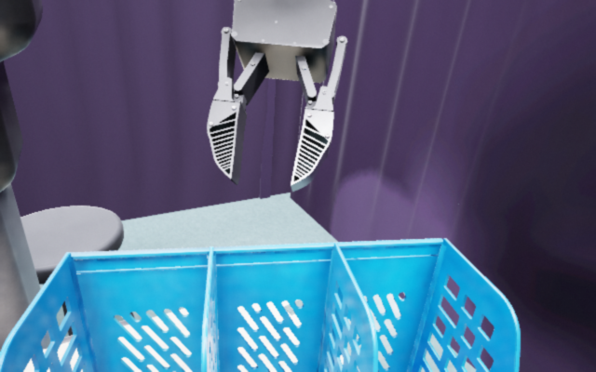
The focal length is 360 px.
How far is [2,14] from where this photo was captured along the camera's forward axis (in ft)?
1.056

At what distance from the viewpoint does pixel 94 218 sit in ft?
3.642

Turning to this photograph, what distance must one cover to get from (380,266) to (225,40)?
0.713 ft

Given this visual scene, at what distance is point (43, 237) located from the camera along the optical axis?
995 millimetres

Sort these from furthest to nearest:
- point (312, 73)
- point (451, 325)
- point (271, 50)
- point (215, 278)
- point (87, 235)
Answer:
point (87, 235) > point (312, 73) > point (271, 50) > point (451, 325) > point (215, 278)

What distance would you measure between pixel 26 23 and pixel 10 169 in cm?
16.9

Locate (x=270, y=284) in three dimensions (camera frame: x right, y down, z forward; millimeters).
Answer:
(-20, 70, 256)

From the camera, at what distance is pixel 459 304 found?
0.804 ft

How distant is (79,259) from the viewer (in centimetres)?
22.3

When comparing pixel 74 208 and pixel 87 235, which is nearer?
pixel 87 235

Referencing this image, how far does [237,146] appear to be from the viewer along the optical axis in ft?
0.915

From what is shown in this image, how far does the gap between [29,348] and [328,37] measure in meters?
0.262

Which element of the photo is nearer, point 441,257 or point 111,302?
point 111,302

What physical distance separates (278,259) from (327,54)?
0.535ft

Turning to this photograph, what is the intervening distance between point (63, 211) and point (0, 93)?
2.806 feet

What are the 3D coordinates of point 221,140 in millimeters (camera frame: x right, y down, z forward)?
(-58, -34, 274)

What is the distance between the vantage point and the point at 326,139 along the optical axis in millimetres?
271

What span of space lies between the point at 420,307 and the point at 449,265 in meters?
0.055

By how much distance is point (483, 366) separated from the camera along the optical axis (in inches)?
8.76

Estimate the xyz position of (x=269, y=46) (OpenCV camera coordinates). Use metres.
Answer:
(-0.022, -0.108, 0.277)

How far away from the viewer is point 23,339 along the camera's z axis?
164 mm

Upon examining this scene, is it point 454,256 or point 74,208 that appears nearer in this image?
point 454,256

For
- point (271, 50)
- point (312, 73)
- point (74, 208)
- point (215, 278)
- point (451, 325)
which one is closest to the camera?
point (215, 278)
